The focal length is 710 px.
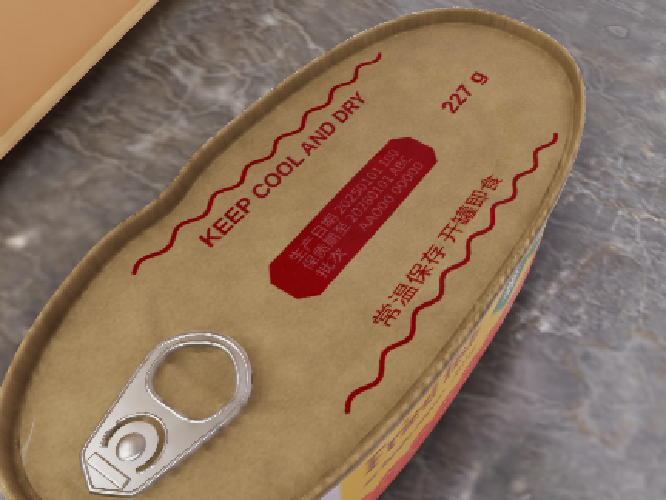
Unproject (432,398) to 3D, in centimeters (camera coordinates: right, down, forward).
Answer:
(2.0, 2.9, 13.9)

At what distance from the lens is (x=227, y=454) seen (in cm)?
12.3

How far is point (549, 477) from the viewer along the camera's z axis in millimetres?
156

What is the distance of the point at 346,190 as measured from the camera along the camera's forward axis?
0.156m

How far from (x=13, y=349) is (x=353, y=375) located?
95 millimetres

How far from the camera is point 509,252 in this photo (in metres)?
0.142

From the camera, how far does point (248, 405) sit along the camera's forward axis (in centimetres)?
12.8

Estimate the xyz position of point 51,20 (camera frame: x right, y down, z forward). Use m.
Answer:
(-0.077, -0.065, 0.209)

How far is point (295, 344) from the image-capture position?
0.135 metres

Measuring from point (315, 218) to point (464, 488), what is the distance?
0.067 meters

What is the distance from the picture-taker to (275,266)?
0.146 metres

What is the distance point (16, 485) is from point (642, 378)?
0.433 feet

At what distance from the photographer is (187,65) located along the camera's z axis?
0.242m

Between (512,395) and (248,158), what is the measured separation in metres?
0.083
